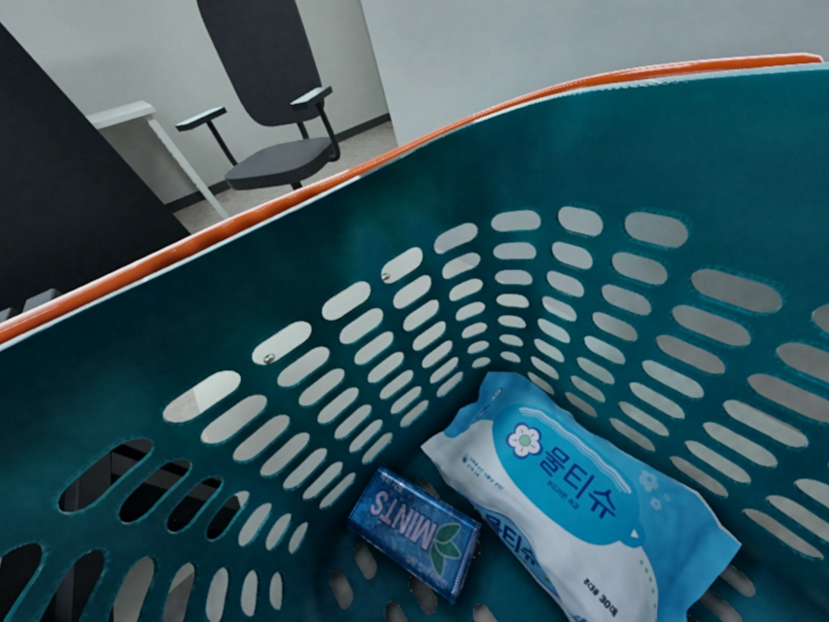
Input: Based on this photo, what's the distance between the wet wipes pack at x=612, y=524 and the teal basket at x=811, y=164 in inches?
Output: Close to 6.0 inches.
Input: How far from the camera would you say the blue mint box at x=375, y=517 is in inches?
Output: Estimated at 7.4 inches.
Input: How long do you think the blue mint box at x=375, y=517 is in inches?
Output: I make the blue mint box at x=375, y=517 about 3.0 inches.
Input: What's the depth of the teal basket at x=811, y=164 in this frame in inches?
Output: The camera is 3.2 inches from the teal basket at x=811, y=164.
